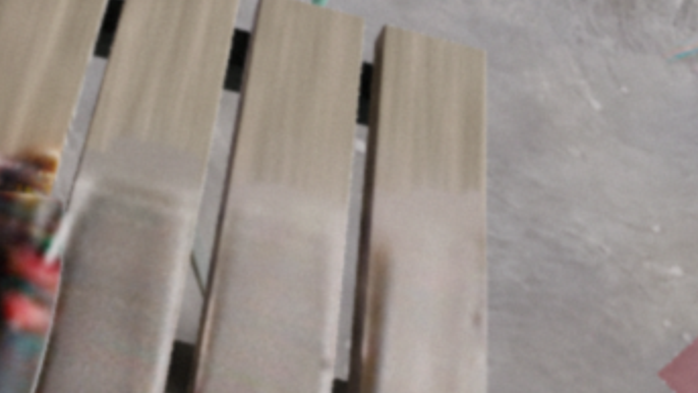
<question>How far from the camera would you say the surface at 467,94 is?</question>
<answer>19.3in</answer>
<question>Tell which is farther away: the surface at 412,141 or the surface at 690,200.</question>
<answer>the surface at 690,200</answer>
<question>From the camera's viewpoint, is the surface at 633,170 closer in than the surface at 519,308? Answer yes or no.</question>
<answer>no</answer>
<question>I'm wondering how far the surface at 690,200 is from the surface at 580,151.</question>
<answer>4.8in</answer>
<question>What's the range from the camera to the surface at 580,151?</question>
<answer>42.5in</answer>
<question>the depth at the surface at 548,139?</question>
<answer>42.3in</answer>
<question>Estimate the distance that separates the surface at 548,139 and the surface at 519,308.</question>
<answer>8.4in</answer>
